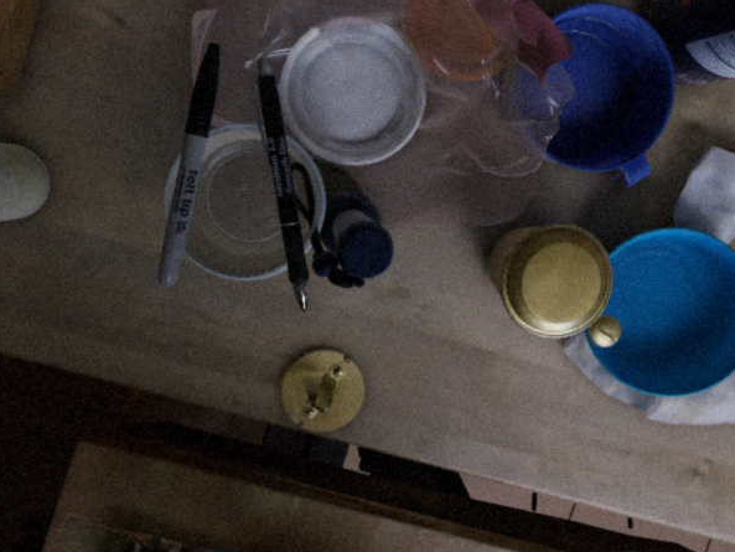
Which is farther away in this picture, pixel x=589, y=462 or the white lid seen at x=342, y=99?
pixel x=589, y=462
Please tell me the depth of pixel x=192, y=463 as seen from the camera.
approx. 537 millimetres
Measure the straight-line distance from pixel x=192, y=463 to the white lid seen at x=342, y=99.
approx. 306 millimetres
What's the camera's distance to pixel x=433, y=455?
approx. 493 millimetres
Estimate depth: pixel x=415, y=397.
approx. 484 millimetres
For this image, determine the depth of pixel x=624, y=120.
approx. 455 millimetres
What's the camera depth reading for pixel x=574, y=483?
approx. 508 millimetres
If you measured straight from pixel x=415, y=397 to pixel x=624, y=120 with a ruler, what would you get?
approx. 249 millimetres
